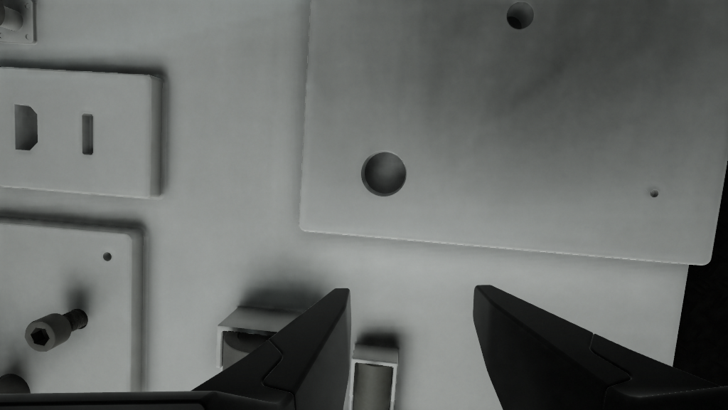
Which way should you move, and how far in each direction, so you point directly at the small grey bolt at pixel (50, 329) (cm)? Format: JSON Count right and down as positive.
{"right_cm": -13.4, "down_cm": 3.2}

Which way should you move, and how far in each direction, so you point directly at the spot at (393, 97) (cm)? Format: JSON Count right and down as positive.
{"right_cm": -0.3, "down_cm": -5.4}

Which way should you move, and how far in each direction, so you point directly at the spot at (5, 143) (cm)? Format: JSON Count right and down as positive.
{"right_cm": -16.4, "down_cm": -3.5}

